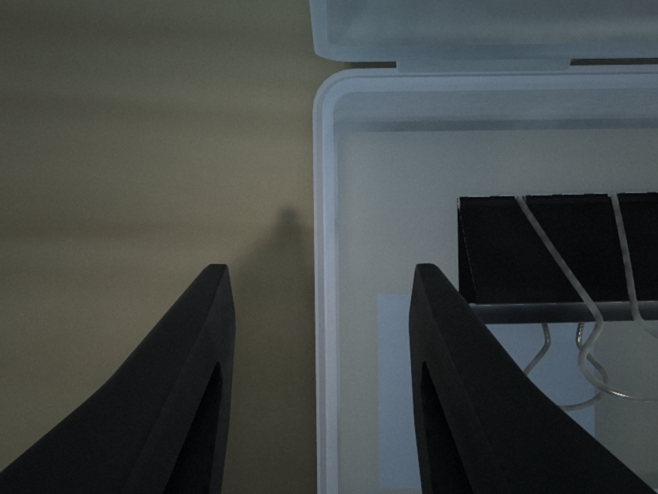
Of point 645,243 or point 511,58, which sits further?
point 645,243

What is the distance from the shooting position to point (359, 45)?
0.107 m

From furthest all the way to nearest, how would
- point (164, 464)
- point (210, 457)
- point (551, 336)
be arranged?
point (551, 336) → point (210, 457) → point (164, 464)

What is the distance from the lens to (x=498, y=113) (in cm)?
14.5

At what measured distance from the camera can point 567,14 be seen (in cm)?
10.7

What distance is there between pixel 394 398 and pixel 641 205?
73 mm

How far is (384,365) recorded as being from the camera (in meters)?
0.151

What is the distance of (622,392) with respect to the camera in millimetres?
108

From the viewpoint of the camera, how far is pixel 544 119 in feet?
0.490

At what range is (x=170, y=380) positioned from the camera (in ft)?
0.218

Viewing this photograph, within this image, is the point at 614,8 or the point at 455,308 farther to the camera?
the point at 614,8

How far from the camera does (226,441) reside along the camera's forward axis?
0.096m

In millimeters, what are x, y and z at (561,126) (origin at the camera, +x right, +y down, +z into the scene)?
(56, -29, 150)

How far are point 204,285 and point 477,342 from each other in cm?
3.8

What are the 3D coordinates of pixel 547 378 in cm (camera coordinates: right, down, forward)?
(5.3, 3.2, 15.1)

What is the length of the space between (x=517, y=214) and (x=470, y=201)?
0.037 feet

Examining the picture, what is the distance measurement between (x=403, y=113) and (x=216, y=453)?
8.8cm
